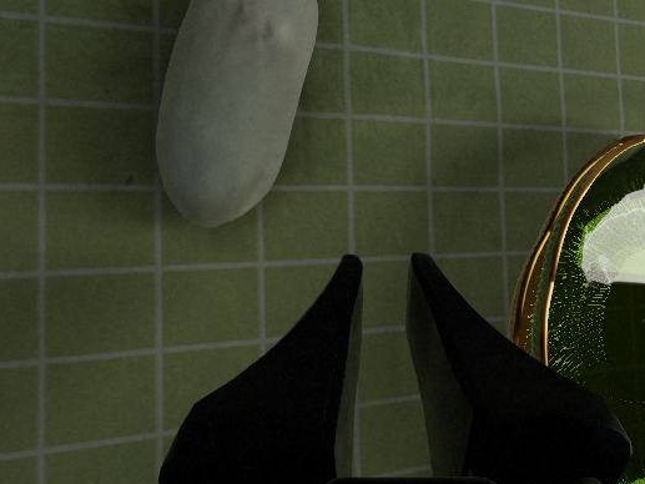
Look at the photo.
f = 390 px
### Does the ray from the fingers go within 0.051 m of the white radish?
nope

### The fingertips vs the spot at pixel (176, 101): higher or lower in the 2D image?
lower

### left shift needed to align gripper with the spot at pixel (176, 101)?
yep

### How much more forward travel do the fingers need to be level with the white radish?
~0.072 m

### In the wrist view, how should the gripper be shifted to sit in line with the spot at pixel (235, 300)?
left 0.075 m and down 0.055 m

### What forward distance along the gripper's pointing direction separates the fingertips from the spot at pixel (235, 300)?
~0.050 m

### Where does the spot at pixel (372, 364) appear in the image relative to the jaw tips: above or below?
below

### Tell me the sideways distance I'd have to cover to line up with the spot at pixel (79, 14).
left 0.144 m

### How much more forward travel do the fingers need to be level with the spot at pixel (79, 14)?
~0.109 m

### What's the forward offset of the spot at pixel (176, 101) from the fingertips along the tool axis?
~0.055 m

